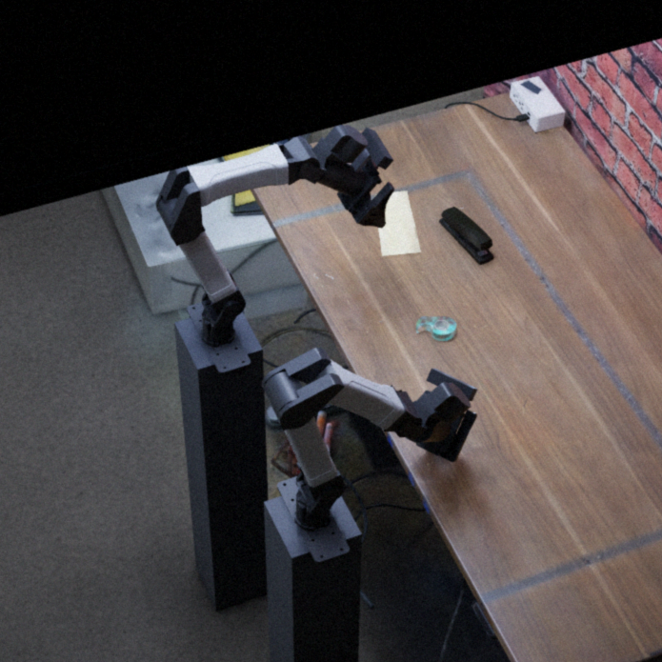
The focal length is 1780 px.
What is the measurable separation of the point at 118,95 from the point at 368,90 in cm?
23.7

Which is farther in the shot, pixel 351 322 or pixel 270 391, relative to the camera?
pixel 351 322

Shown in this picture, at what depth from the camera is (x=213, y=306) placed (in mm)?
3521

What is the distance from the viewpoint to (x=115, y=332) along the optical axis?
4.820 meters

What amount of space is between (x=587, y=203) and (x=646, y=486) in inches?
30.80

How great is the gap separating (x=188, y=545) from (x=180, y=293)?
0.796 metres

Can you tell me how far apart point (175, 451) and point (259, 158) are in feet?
4.541

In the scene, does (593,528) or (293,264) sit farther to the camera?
(293,264)

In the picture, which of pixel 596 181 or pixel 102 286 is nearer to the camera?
pixel 596 181

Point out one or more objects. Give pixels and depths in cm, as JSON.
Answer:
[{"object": "green tape dispenser", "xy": [448, 325], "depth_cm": 363.4}, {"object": "black stapler", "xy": [476, 241], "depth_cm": 375.3}, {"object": "white power strip box", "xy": [543, 119], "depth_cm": 404.0}]

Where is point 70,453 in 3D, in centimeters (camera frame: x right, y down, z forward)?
(-66.3, 31.2, 453.6)

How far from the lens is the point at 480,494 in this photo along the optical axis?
3.362m

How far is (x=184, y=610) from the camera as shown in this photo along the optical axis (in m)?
4.216

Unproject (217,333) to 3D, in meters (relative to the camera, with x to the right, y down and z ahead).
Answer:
(-0.228, 0.006, 3.588)

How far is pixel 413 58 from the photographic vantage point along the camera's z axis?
1724 millimetres

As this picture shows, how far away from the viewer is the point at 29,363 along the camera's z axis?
186.78 inches

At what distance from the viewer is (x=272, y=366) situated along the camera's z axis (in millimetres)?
4734

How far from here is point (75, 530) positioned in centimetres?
437.3
